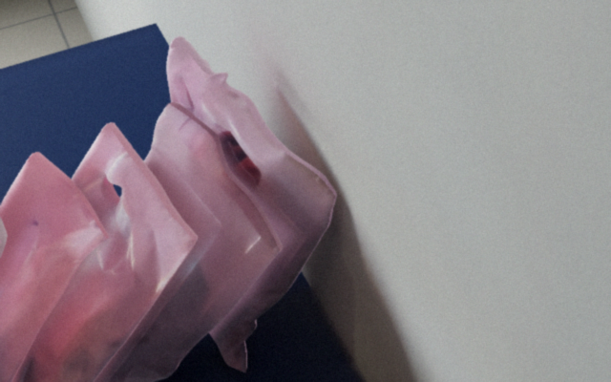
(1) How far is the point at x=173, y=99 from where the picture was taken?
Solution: 0.894 meters
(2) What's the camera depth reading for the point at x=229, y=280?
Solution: 0.804 meters
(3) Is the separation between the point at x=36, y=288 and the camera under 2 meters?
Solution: Yes
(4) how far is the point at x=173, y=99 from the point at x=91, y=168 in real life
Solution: 0.109 meters
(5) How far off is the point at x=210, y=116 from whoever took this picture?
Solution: 0.823 meters
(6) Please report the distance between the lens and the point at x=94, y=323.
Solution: 0.822 meters
